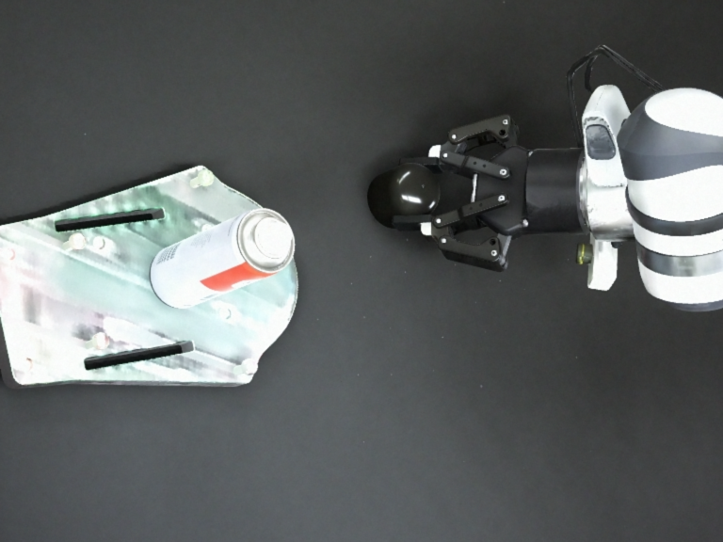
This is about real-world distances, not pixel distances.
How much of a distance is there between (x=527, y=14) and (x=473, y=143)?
21.8 centimetres

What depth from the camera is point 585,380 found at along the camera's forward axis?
1840 millimetres

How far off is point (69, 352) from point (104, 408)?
2.37 inches

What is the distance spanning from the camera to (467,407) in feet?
5.755

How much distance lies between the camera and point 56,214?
60.54 inches

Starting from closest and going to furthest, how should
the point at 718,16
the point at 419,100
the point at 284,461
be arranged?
the point at 284,461 → the point at 419,100 → the point at 718,16

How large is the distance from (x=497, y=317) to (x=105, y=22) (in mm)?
455

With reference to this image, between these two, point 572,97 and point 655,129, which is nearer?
point 655,129

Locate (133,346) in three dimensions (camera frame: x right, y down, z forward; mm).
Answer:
(-182, 60, 1552)

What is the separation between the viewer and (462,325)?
1.771 m

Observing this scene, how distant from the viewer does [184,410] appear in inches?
62.59

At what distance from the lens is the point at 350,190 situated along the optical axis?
1731mm

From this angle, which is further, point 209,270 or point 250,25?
point 250,25

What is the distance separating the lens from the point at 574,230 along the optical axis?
5.453 ft

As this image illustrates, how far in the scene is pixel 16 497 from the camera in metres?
1.491

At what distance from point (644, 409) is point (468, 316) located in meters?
0.221

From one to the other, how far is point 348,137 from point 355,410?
0.247 meters

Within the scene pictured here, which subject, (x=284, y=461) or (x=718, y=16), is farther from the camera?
(x=718, y=16)

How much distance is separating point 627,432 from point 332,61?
455mm

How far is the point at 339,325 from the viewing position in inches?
66.68

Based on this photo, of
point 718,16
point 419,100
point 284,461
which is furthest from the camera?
point 718,16

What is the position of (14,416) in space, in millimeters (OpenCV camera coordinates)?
(-268, 113, 1504)

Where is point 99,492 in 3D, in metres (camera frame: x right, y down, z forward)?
(-0.206, 0.175, 1.531)
